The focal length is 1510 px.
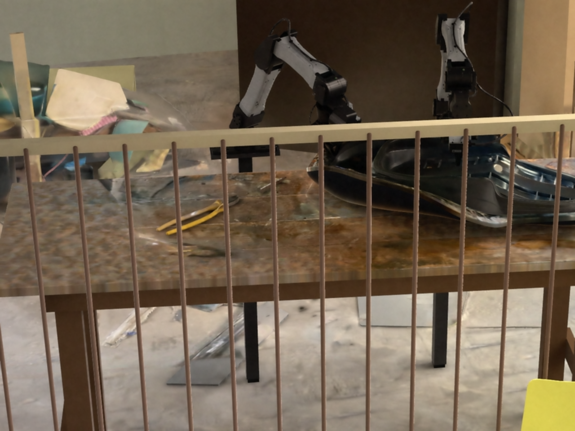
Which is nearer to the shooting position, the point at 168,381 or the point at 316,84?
the point at 316,84

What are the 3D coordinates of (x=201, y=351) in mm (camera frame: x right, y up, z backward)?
(-289, -459, -5102)

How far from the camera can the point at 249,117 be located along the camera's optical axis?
4480 mm

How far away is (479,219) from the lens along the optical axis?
13.213 feet

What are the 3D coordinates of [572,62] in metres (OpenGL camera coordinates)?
(1.048, 0.564, -5.556)

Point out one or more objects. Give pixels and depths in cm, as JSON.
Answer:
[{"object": "pliers", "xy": [212, 207], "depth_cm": 425.4}, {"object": "pale wooden stick", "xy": [20, 54], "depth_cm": 586.6}]

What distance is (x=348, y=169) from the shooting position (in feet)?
13.599

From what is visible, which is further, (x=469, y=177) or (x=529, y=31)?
(x=529, y=31)

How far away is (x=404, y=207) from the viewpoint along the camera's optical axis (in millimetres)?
4105

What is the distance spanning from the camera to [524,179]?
419.6cm

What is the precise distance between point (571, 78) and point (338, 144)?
5.348 ft

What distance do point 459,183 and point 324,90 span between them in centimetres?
45.0

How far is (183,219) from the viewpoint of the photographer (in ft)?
13.796

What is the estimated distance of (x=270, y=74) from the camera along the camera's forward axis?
435.7cm

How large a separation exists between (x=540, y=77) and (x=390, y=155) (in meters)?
1.706

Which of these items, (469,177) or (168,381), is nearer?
(469,177)

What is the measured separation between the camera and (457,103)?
411.2cm

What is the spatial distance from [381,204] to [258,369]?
1027mm
